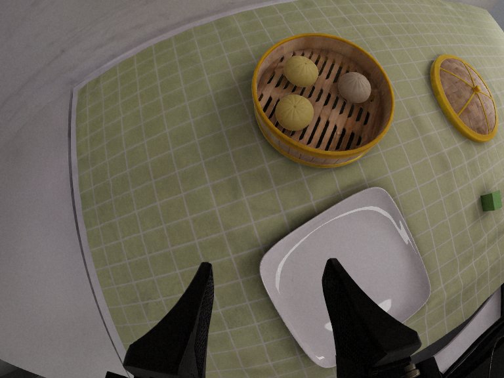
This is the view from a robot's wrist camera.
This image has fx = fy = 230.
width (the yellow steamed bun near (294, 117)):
54 millimeters
